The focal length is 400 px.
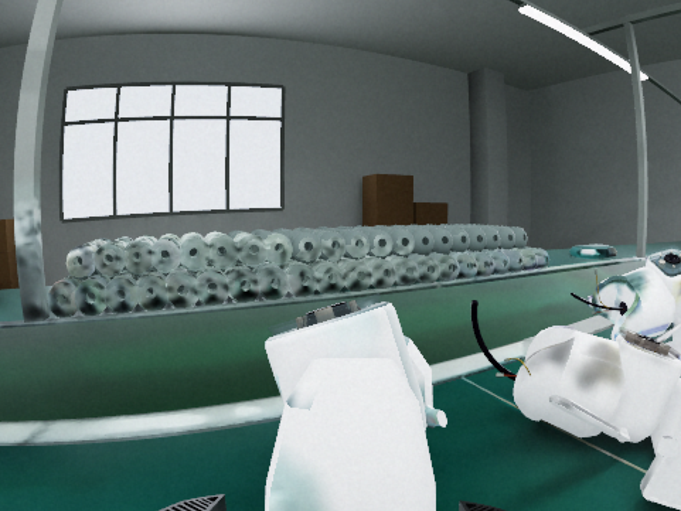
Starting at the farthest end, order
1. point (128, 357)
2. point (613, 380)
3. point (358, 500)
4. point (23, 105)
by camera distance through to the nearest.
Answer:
1. point (23, 105)
2. point (128, 357)
3. point (613, 380)
4. point (358, 500)

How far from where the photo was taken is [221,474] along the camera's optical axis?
25.5 cm

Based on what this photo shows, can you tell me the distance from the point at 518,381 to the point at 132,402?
1.219 feet

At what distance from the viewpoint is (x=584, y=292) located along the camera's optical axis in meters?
0.825

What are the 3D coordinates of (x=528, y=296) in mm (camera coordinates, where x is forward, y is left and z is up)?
(810, -416, -90)

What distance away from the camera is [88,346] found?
518 millimetres

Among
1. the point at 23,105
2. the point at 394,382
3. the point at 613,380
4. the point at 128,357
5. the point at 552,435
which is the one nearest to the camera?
the point at 394,382

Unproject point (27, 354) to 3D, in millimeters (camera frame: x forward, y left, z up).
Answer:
(458, 475, -143)

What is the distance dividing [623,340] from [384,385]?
23.7cm

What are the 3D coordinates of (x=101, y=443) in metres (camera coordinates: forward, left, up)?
(0.276, 0.211, -0.160)

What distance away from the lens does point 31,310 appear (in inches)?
23.77

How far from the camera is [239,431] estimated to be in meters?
0.319

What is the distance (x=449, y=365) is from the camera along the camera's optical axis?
1.465 feet

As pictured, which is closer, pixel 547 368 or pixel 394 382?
pixel 394 382

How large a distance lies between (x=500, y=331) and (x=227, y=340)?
42.0 centimetres

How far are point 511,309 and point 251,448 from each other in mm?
582

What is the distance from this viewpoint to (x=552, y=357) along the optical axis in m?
0.261

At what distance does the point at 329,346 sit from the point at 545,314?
0.628 metres

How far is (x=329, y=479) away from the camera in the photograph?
0.124 metres

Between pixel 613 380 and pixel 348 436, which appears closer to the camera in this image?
pixel 348 436

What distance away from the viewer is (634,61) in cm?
127.1

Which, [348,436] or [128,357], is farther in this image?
[128,357]

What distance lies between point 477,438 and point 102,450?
318 mm
